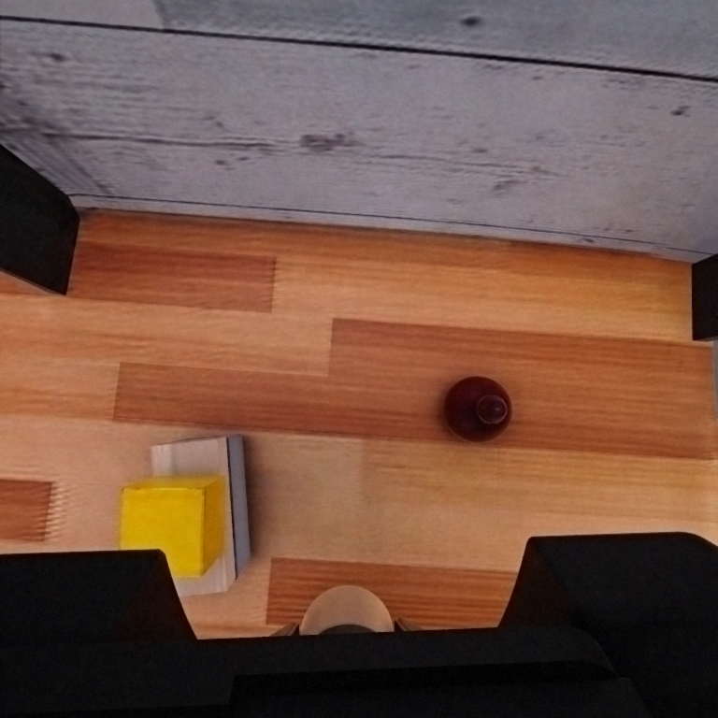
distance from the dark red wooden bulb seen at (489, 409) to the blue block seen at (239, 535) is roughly 0.12 meters
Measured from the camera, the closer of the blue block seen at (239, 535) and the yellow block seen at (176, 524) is the yellow block.
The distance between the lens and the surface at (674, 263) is 0.25 meters.
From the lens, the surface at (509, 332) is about 0.24 meters away.
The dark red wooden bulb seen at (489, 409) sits 0.19 meters from the camera.
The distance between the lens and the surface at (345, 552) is 0.23 meters.
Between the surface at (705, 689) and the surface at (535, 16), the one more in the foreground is the surface at (705, 689).
